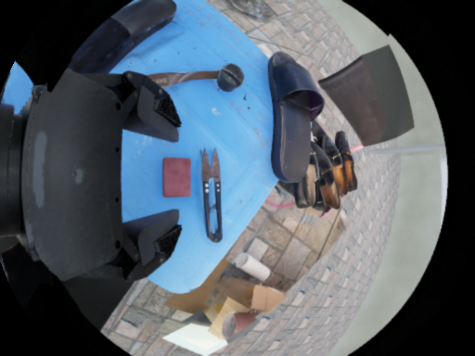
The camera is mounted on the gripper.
**Width across the thread snips, please.**
28mm

**So how long's the thread snips?**
120mm

**Tell me: the black slide sandal at 309,102 or the maroon sanding block, which is nearer the camera?**
the maroon sanding block

**Let me check the distance from the thread snips at 211,174 to the black slide sandal at 309,102.**
268mm

**Next: the folding chair or the thread snips, which is closer to the camera?**
the thread snips

